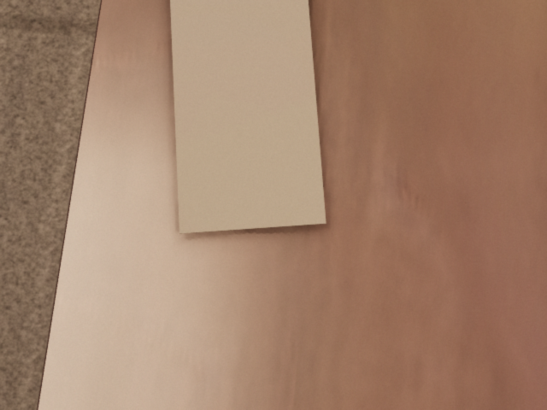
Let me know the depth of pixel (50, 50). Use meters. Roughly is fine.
The z-distance from the camera to pixel (50, 50) is 1.31 metres.
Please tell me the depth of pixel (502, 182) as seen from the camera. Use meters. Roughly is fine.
The image puts pixel (502, 182) at a depth of 0.36 metres.
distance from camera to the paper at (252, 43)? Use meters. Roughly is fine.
The depth at the paper at (252, 43) is 0.37 metres.
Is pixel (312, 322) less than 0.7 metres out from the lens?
yes
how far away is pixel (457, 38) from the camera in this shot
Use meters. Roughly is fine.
The range from the camera to pixel (457, 38) is 0.37 metres.
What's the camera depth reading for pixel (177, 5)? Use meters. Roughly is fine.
The z-distance from the camera to pixel (177, 5) is 0.37 metres.
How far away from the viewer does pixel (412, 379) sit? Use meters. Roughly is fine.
From the lens, pixel (412, 379) is about 0.34 metres away.
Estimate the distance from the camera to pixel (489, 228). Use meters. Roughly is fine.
Relative to the camera, pixel (489, 228) sits at a depth of 0.35 metres.
